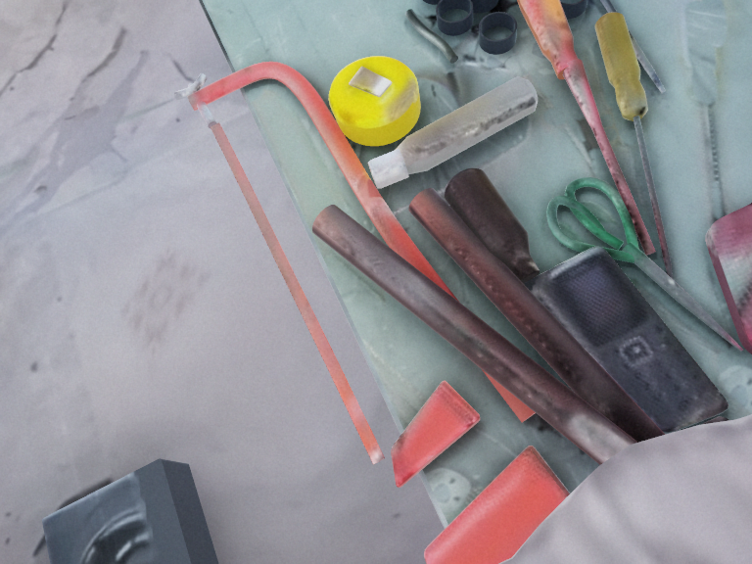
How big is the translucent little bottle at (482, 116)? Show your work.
Actual size ≈ 10.6 cm
Edge pixels: (404, 160), (534, 89)
Size in pixels = √((534 - 404)² + (160 - 89)²) = 148 px
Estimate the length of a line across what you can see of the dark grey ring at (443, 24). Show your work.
Actual size ≈ 2.9 cm
Edge pixels: (436, 18), (472, 18)
Size in pixels = 472 - 436 = 36 px
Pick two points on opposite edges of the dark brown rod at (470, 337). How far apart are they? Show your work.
Actual size ≈ 2.3 cm
Edge pixels: (459, 351), (483, 321)
Size in pixels = √((483 - 459)² + (351 - 321)²) = 38 px
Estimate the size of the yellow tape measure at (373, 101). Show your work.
Actual size ≈ 6.6 cm
Edge pixels: (334, 117), (417, 84)
Size in pixels = √((417 - 334)² + (117 - 84)²) = 89 px
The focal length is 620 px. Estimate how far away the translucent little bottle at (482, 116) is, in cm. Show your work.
Distance from the camera = focal length · actual size / size in pixels = 620 · 10.6 / 148 = 44.4 cm
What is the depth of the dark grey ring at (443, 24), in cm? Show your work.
Distance from the camera = focal length · actual size / size in pixels = 620 · 2.9 / 36 = 49.9 cm
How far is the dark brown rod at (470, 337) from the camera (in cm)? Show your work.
Distance from the camera = focal length · actual size / size in pixels = 620 · 2.3 / 38 = 37.5 cm
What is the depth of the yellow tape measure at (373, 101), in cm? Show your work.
Distance from the camera = focal length · actual size / size in pixels = 620 · 6.6 / 89 = 46.0 cm
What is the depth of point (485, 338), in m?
0.36
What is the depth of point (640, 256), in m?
0.40
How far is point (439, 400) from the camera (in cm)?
38.6
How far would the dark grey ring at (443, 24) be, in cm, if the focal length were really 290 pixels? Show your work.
Distance from the camera = focal length · actual size / size in pixels = 290 · 2.9 / 36 = 23.4 cm
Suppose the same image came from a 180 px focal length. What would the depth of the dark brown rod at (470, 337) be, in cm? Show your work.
Distance from the camera = focal length · actual size / size in pixels = 180 · 2.3 / 38 = 10.9 cm
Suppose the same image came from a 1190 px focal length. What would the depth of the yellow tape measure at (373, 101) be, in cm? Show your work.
Distance from the camera = focal length · actual size / size in pixels = 1190 · 6.6 / 89 = 88.2 cm
